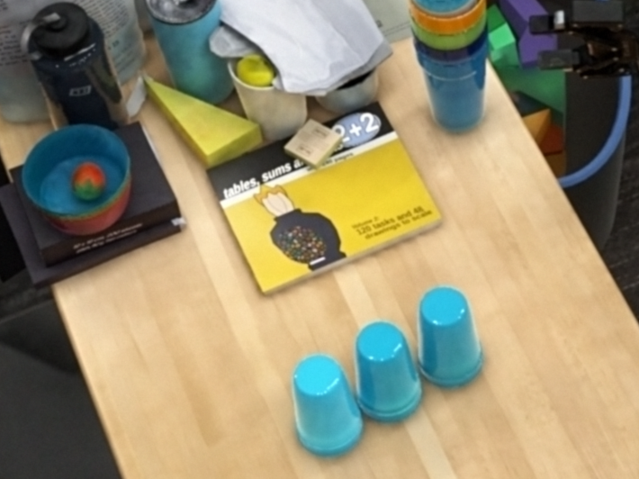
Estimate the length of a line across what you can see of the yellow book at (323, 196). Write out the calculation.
Physical size ≈ 22.7 cm
Edges: (234, 233), (411, 161)
Apparent size = sqrt((411 - 234)^2 + (233 - 161)^2) = 191 px
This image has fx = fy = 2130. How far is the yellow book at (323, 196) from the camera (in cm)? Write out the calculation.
Distance from the camera = focal length * physical size / apparent size = 2130 * 22.7 / 191 = 253.1 cm
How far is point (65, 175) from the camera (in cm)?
249.1
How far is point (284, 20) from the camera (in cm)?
254.3
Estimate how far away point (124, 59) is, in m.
2.629
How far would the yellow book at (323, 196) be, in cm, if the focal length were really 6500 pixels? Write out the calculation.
Distance from the camera = focal length * physical size / apparent size = 6500 * 22.7 / 191 = 772.5 cm
